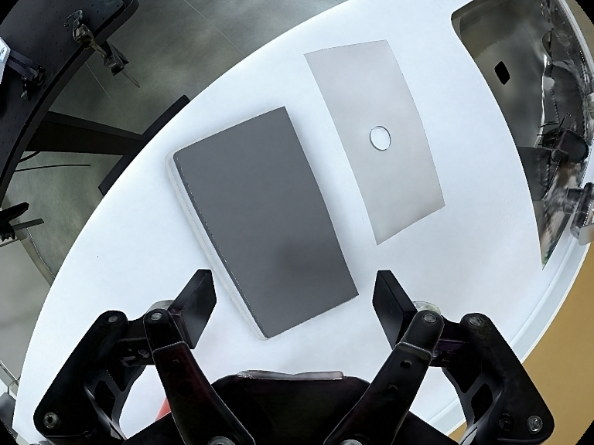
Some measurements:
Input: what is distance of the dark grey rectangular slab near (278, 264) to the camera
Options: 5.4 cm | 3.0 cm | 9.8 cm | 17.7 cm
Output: 17.7 cm
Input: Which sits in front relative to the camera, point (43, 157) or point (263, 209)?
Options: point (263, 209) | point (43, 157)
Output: point (263, 209)
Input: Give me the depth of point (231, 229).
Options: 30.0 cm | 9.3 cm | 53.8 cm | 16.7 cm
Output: 16.7 cm
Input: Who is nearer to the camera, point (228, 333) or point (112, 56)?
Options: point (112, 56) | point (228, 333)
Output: point (228, 333)
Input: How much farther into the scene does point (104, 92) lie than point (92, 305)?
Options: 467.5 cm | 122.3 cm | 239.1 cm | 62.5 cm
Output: 62.5 cm
